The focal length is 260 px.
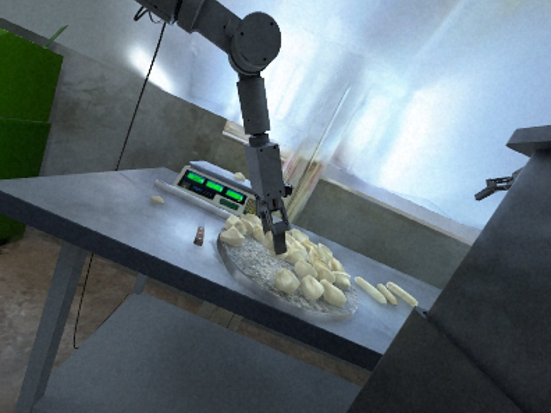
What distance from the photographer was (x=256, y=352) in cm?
121.2

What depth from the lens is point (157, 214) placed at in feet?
2.016

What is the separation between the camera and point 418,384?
0.788 ft

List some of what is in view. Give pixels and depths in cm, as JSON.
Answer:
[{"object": "round speckled grey tray", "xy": [251, 256], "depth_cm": 58.7}]

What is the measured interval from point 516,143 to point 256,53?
29.0 cm

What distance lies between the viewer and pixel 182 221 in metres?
0.647

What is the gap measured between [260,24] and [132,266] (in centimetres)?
42.2

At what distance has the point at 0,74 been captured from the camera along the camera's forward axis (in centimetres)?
98.9

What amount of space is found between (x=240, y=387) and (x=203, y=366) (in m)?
0.163

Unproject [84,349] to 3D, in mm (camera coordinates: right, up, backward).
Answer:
(-680, -496, -814)

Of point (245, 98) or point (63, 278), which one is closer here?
point (245, 98)

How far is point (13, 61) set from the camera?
40.14 inches

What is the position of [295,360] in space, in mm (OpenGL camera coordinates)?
(68, -770, -1291)

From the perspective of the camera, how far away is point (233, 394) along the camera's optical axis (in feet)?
3.101

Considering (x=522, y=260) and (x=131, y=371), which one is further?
(x=131, y=371)

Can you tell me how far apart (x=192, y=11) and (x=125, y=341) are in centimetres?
108.4

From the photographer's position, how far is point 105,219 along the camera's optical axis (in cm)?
47.3

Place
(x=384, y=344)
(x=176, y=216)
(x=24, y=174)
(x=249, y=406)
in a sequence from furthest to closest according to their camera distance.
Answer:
(x=24, y=174)
(x=249, y=406)
(x=176, y=216)
(x=384, y=344)
